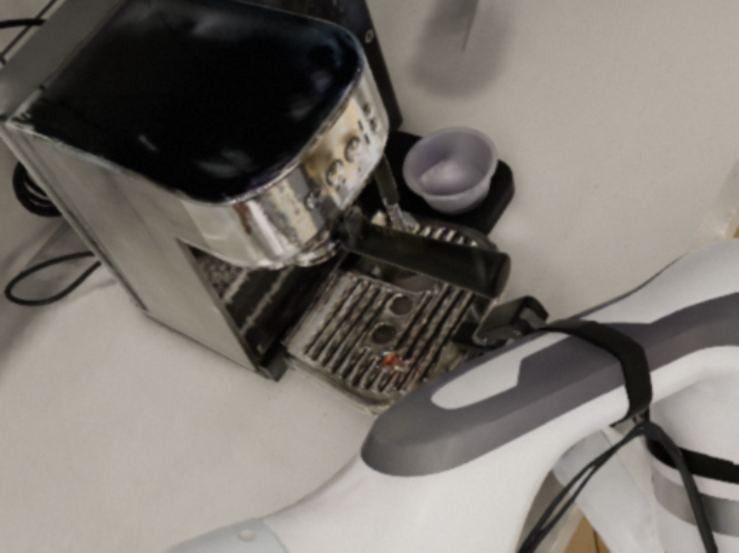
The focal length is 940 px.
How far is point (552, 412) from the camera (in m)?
0.389
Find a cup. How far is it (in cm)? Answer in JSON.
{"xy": [447, 170], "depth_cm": 88.9}
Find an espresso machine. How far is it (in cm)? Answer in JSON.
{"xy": [207, 185], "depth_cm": 58.5}
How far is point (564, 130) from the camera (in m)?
0.904
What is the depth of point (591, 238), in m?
0.825
